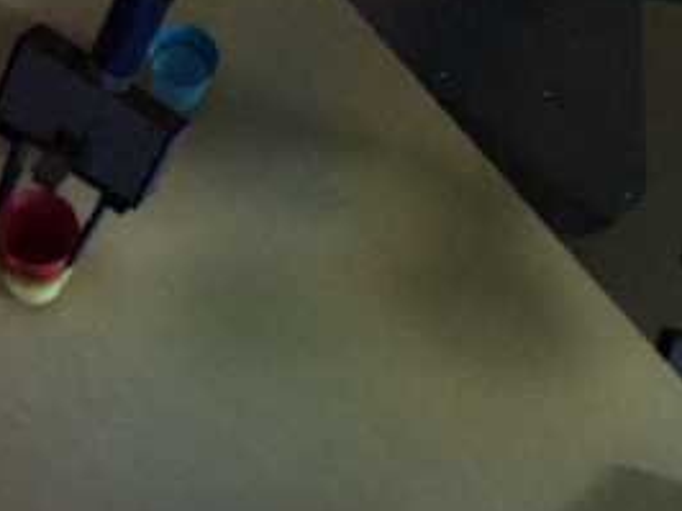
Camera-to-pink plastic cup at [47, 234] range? 115 centimeters.
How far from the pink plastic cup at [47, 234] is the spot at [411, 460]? 46 centimeters.
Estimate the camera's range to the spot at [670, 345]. 183 centimeters.
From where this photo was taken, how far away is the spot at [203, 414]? 121 centimeters.
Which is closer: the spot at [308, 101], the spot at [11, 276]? The spot at [11, 276].
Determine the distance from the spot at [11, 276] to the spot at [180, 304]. 20 centimeters.
